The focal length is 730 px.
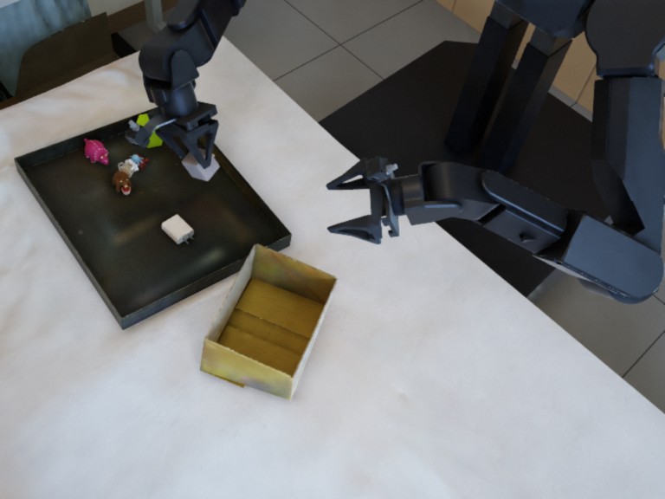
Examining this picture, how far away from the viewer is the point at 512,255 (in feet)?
4.904

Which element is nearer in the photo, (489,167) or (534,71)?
(534,71)

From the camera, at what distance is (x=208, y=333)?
3.430ft

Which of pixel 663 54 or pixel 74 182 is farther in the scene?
pixel 74 182

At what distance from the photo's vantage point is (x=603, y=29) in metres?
1.058

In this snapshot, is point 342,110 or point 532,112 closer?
point 532,112

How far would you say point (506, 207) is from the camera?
41.33 inches

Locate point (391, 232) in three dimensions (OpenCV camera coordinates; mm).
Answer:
(88, -25, 1074)

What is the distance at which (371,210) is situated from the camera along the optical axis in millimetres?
1044

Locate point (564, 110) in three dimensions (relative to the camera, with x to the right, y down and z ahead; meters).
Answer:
(0.565, -0.337, 1.762)

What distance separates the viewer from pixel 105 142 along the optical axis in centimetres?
136.7

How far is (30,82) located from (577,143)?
1.301 m

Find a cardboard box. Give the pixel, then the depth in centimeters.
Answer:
[259, 302], 118.5 centimeters

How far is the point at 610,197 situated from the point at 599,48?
0.753 ft

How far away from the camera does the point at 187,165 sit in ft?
3.936

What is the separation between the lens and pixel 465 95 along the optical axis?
4.991 ft

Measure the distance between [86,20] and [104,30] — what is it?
0.209 feet

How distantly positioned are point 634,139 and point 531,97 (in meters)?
0.361

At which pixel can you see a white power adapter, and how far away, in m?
[182,234], 1.246 m
